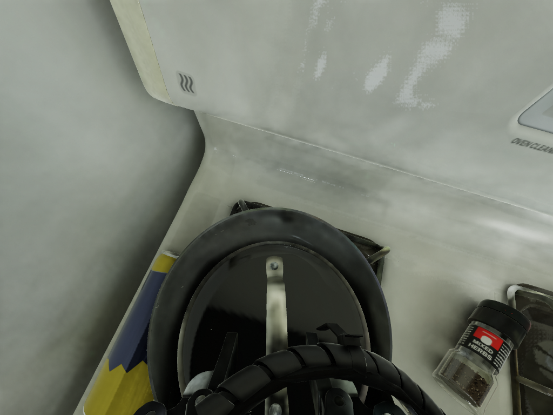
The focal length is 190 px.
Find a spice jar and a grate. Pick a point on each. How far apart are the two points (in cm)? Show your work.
Spice jar: pixel (508, 325), depth ≈ 21.0 cm
Grate: pixel (517, 393), depth ≈ 22.4 cm
Gap in the image plane ≈ 9.2 cm
Depth gap = 22.4 - 21.0 = 1.4 cm
Straight-line distance = √(gap in the image plane² + depth gap²) = √(9.2² + 1.4²) = 9.3 cm
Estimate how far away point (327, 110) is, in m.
0.14
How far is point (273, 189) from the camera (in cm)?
28.9
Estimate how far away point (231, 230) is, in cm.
20.3
